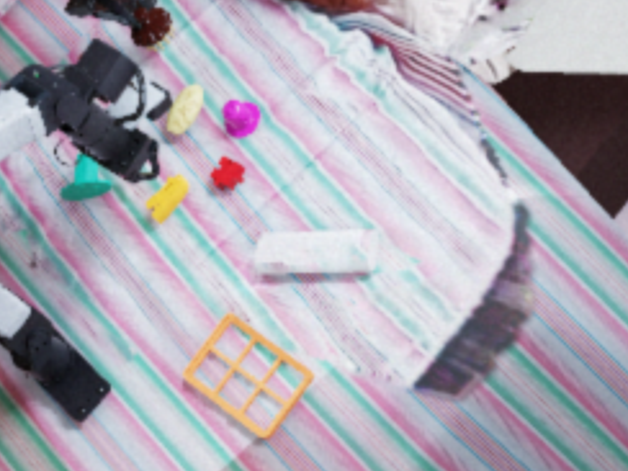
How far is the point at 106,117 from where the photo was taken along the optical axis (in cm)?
235.3

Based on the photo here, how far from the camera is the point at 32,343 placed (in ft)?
7.896

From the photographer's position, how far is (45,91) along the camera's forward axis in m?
2.243

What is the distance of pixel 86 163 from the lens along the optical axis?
8.563ft

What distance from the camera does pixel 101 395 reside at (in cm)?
246.5

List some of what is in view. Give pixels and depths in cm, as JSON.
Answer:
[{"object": "white rounded case", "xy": [286, 256], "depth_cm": 240.5}]

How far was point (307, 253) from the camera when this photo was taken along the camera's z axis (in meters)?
2.392

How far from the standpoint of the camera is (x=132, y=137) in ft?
7.878

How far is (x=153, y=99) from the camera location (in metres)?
2.408
